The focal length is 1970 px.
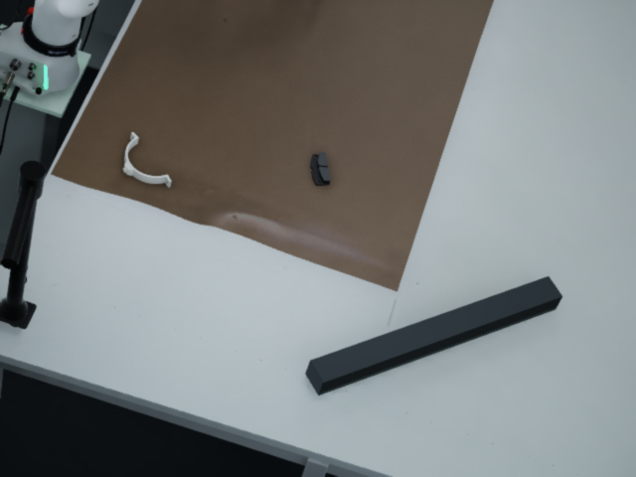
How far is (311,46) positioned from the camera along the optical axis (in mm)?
4745

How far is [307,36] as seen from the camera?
476.3cm

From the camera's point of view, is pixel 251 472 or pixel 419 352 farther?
pixel 251 472

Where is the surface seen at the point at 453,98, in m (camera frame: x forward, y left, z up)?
(4.725, -0.326, 0.335)

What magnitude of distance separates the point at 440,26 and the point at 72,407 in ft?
4.31

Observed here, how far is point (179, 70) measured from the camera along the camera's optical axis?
4.62 metres

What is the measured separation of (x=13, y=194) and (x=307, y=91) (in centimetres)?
82.7

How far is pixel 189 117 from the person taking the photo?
4538 millimetres

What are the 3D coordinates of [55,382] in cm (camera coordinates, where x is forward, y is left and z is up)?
(410.8, 54.9, -30.0)

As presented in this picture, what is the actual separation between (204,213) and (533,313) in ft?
2.50

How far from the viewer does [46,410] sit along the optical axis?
4.84 m

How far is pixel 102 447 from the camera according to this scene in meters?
4.82

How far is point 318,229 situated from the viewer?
440.9cm

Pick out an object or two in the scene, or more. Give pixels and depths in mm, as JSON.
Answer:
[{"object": "dark grey curved block", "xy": [323, 176], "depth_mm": 4484}]

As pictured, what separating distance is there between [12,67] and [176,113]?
40.2 cm

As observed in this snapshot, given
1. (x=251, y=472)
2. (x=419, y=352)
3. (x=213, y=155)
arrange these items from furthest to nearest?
(x=251, y=472)
(x=213, y=155)
(x=419, y=352)

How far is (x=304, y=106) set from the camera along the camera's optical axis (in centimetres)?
462.3

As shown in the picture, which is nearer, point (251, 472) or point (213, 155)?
point (213, 155)
